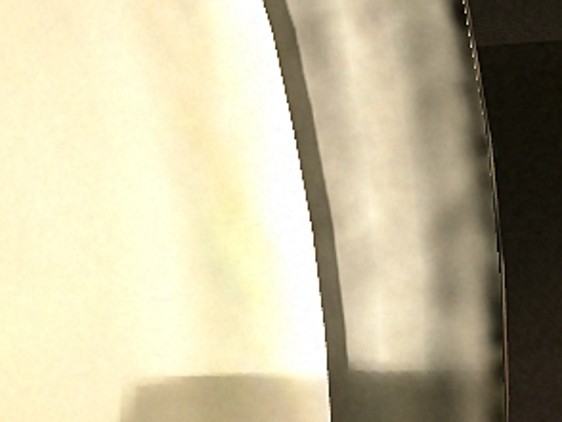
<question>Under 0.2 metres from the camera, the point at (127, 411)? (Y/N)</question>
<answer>Y</answer>
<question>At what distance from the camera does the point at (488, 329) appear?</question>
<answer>About 0.112 metres</answer>
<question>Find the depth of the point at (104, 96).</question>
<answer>About 0.111 metres</answer>
